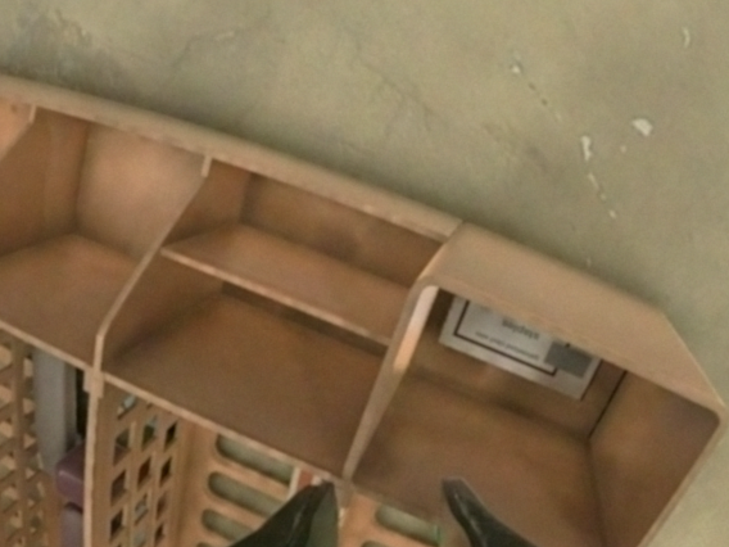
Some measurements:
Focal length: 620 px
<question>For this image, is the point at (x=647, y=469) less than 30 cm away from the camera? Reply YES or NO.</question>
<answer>YES</answer>
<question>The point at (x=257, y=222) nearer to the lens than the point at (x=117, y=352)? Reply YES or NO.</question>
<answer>NO</answer>
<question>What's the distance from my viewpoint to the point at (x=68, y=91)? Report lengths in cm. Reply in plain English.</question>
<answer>24.2 cm, roughly.</answer>
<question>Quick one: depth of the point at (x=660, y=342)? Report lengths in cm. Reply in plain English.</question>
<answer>That's 15.9 cm.</answer>
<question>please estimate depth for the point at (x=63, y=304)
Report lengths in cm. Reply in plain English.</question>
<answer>Somewhere near 19.8 cm.</answer>
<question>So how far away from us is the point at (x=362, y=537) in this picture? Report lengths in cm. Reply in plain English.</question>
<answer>It's 26.3 cm away.</answer>
